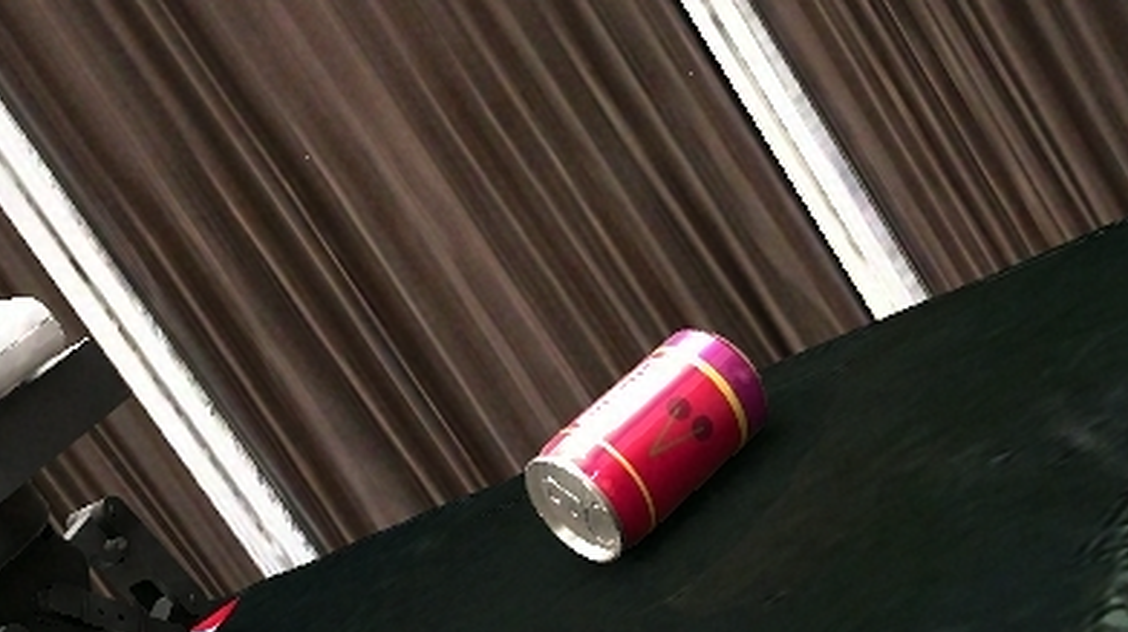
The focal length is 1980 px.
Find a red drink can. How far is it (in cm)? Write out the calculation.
Pixel: (696, 428)
Opposite edges: (551, 530), (744, 358)
Size in the image = √((744 − 551)² + (530 − 358)²) = 259 px
True size ≈ 10.0 cm
Distance from the camera = focal length × true size / size in the image = 1980 × 10.0 / 259 = 76.4 cm
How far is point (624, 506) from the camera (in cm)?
73.4
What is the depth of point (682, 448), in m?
0.747
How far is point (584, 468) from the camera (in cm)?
73.4
